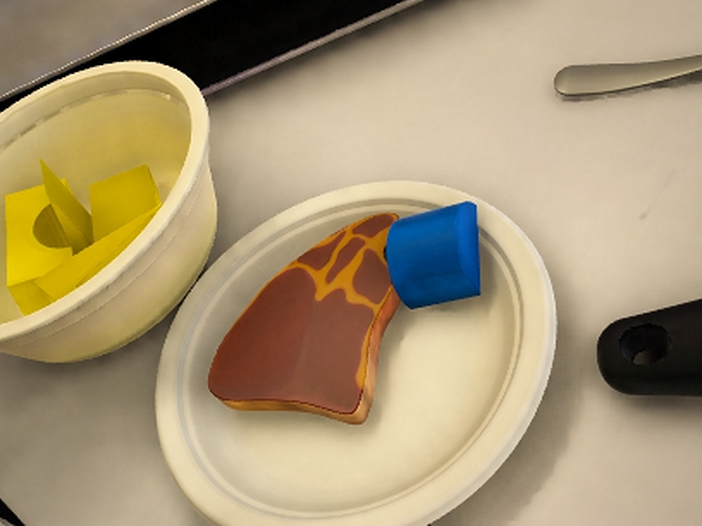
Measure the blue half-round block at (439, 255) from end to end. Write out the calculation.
True size ≈ 3.3 cm
Endpoints: (387, 266), (478, 247)
Size in the image = sqrt((478 - 387)^2 + (266 - 247)^2) = 93 px
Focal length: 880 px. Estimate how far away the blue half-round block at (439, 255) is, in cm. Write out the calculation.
Depth = focal length * true size / size in the image = 880 * 3.3 / 93 = 31.2 cm
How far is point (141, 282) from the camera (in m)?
0.34
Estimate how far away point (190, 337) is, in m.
0.34
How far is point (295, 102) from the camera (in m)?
0.44
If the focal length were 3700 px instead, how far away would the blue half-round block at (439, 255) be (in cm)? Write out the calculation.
Depth = focal length * true size / size in the image = 3700 * 3.3 / 93 = 131.3 cm
